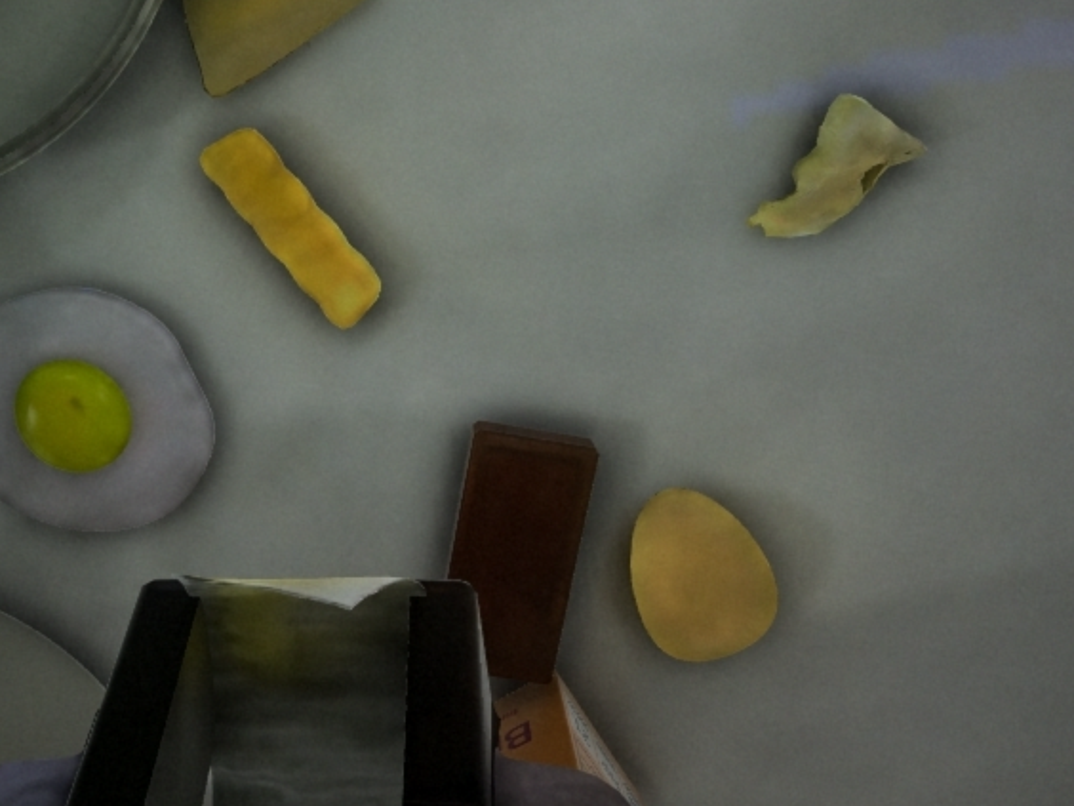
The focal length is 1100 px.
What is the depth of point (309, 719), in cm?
12.7
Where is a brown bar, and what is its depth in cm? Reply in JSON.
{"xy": [528, 469], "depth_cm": 28.0}
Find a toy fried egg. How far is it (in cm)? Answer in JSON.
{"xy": [46, 414], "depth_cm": 28.1}
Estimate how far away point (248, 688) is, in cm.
12.6
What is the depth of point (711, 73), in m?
0.266
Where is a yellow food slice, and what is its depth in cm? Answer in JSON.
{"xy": [707, 574], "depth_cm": 28.6}
